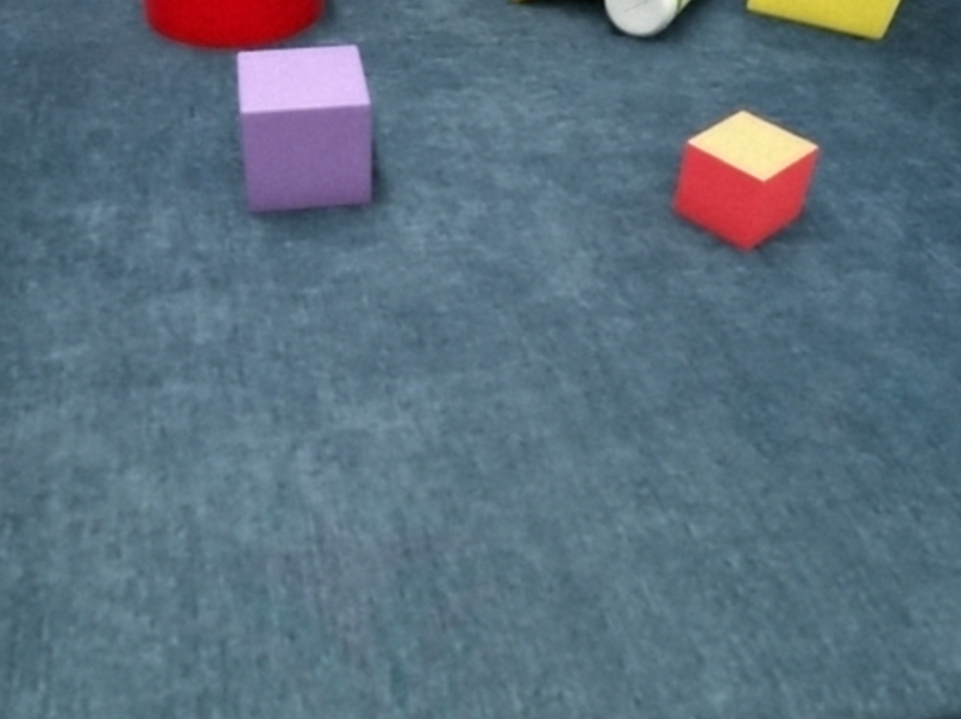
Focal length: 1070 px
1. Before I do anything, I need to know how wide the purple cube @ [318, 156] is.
5.2 cm.
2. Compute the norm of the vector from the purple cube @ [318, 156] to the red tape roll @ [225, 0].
15.4 cm.
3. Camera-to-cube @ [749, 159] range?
42.1 cm.
